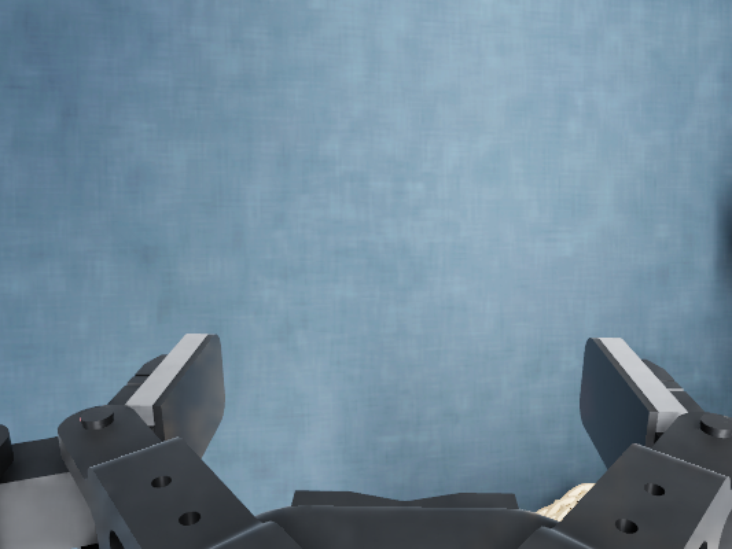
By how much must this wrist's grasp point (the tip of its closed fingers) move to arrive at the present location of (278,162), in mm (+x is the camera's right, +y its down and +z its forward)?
(-46, -69, 113)

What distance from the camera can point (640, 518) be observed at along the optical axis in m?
0.071

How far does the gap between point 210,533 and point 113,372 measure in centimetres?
20.7

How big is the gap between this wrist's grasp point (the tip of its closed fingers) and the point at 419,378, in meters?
0.125

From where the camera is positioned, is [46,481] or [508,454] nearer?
[46,481]

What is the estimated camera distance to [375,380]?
0.272 metres

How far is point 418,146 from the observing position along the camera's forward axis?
273 mm

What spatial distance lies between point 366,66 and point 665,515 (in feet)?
0.768

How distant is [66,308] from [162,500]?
204 millimetres

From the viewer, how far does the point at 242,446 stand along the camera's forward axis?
26.4 centimetres

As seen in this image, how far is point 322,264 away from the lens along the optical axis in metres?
0.268

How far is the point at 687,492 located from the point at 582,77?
247 millimetres

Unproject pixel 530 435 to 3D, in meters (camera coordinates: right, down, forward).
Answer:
(0.075, 0.074, 0.281)

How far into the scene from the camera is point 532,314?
0.922 feet

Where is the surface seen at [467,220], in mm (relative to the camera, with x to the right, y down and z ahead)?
(46, -24, 277)

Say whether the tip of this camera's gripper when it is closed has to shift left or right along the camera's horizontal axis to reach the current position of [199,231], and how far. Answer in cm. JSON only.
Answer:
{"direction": "left", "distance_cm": 7.8}

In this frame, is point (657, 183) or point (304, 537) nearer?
point (304, 537)

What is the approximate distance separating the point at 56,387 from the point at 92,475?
0.195 meters

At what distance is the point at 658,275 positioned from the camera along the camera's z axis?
0.949ft

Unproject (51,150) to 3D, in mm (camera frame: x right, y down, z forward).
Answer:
(-127, -50, 254)

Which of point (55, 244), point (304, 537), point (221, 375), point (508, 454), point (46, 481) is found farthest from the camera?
point (508, 454)

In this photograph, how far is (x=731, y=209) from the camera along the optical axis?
0.294 meters

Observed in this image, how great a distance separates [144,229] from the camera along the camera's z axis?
0.259 m

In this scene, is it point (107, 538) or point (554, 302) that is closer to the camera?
point (107, 538)

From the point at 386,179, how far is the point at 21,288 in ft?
0.511

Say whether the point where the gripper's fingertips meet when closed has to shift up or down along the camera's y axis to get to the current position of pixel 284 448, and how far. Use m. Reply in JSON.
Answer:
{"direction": "down", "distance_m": 0.053}

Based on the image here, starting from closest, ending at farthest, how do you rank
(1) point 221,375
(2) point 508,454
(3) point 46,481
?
1. (3) point 46,481
2. (1) point 221,375
3. (2) point 508,454
